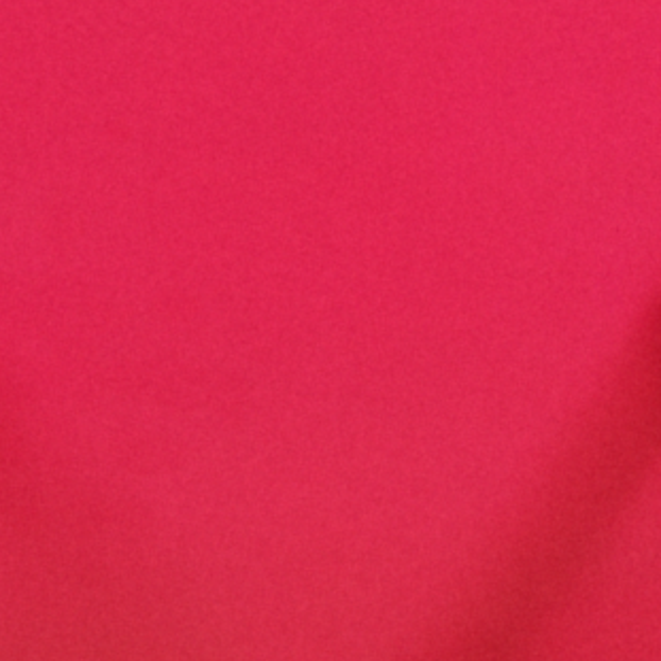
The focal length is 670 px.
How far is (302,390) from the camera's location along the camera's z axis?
0.081m

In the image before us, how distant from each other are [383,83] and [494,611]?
7.0cm

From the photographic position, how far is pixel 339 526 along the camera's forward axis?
0.087 meters

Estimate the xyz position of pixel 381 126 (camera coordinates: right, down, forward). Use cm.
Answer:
(0.5, -2.1, 7.2)

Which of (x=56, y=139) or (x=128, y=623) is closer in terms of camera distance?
(x=56, y=139)

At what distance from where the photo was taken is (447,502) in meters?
0.086

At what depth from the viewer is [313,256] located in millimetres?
76

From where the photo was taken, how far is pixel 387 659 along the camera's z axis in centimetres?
9.4

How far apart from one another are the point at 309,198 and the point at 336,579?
0.051 meters

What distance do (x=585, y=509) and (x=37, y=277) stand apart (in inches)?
2.88

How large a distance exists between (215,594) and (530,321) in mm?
55

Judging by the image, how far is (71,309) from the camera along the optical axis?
77 mm

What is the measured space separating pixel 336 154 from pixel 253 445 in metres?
0.036

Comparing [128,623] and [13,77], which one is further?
[128,623]

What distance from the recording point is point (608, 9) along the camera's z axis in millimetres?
69

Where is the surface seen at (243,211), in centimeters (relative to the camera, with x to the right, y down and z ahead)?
(-1.0, -1.3, 7.4)

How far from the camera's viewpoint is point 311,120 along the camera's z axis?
2.80 inches

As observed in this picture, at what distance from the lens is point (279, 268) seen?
0.076 metres

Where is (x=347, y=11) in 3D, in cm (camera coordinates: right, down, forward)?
(0.2, -3.1, 6.8)
